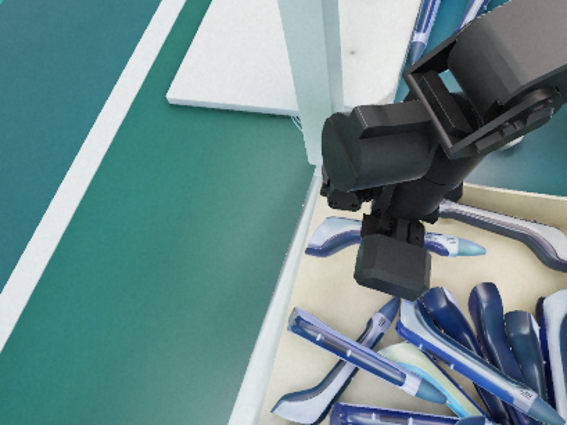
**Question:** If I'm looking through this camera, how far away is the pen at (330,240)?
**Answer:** About 52.8 cm from the camera.

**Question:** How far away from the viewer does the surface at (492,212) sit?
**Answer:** Close to 58.1 cm.

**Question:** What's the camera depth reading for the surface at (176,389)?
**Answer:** The surface at (176,389) sits about 57.5 cm away.

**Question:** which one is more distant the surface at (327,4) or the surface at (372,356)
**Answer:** I'd go with the surface at (372,356).

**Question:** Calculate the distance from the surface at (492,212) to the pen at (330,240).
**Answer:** My estimate is 20.2 cm.

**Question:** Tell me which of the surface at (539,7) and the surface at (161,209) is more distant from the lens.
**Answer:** The surface at (161,209) is the farther one.

